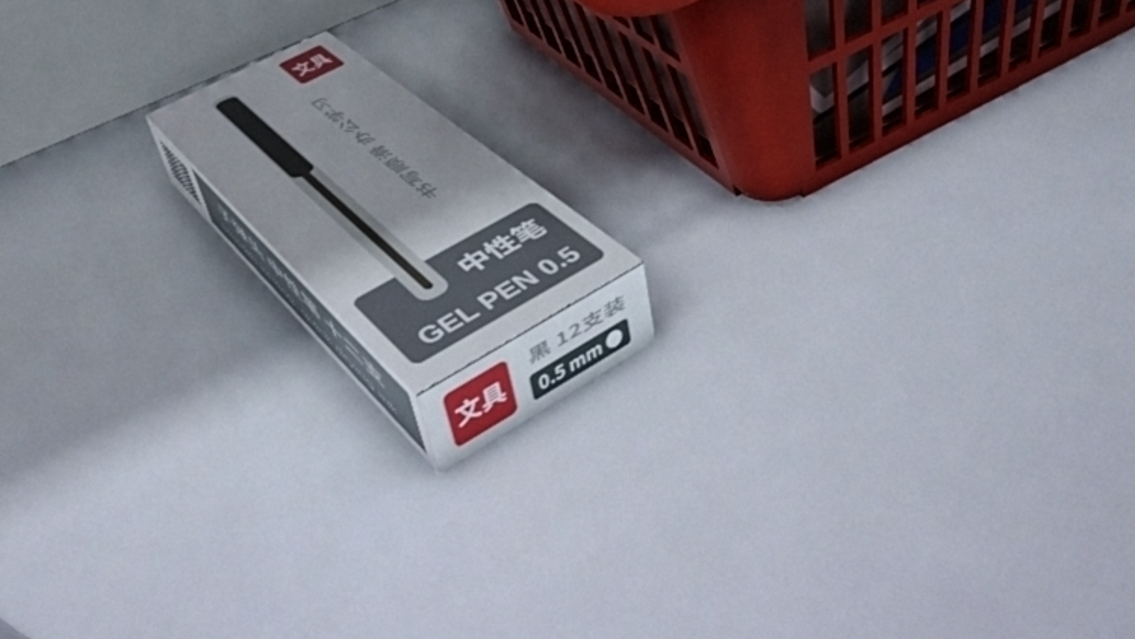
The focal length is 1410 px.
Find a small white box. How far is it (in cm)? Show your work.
Pixel: (357, 227)
Endpoints: (299, 321), (487, 147)
Apparent size = √((487 - 299)² + (321 - 147)²) = 256 px
Real size ≈ 5.9 cm
Distance from the camera = focal length × real size / apparent size = 1410 × 5.9 / 256 = 32.5 cm
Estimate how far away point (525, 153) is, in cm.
36.7
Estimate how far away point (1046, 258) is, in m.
0.301
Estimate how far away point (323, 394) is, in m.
0.308
